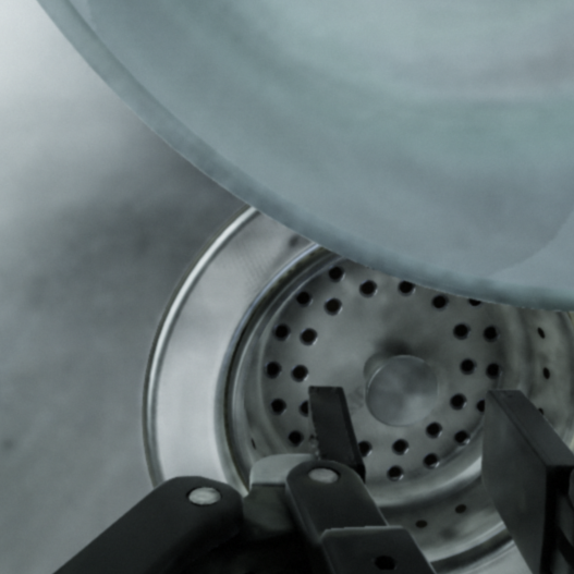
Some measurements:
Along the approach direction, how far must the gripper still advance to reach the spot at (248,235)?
0.5 cm
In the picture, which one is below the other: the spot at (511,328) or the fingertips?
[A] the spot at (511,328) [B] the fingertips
[B]
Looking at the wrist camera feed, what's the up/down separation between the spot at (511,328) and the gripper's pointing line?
Up by 1.3 cm
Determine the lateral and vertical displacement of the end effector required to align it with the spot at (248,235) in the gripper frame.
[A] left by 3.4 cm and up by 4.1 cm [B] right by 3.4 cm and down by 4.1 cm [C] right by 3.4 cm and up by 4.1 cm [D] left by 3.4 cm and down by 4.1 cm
[A]
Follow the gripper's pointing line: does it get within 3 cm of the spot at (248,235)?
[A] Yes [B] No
[B]
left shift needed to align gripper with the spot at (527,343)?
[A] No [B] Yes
[A]
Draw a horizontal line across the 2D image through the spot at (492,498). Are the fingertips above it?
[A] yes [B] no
[A]
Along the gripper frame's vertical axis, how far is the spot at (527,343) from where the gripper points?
Up by 0.9 cm
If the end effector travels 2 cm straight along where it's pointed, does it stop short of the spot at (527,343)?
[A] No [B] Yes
[B]
